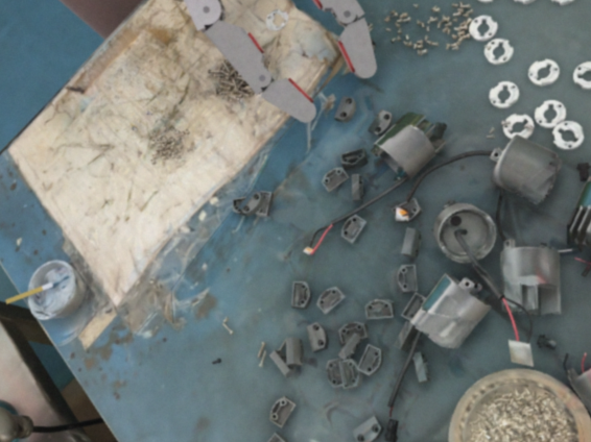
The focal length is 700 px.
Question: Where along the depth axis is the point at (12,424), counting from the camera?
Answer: The scene depth at the point at (12,424) is 832 millimeters.

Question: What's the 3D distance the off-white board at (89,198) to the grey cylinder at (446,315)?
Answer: As the crow flies, the off-white board at (89,198) to the grey cylinder at (446,315) is 402 millimeters.

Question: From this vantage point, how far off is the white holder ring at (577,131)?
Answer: Seen from the camera, the white holder ring at (577,131) lies at a depth of 586 millimeters.

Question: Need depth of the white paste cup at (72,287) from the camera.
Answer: The image puts the white paste cup at (72,287) at a depth of 712 millimeters.

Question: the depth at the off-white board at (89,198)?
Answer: The distance from the camera to the off-white board at (89,198) is 744 millimeters.

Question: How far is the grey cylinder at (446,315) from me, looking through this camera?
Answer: The grey cylinder at (446,315) is at a depth of 542 millimeters.

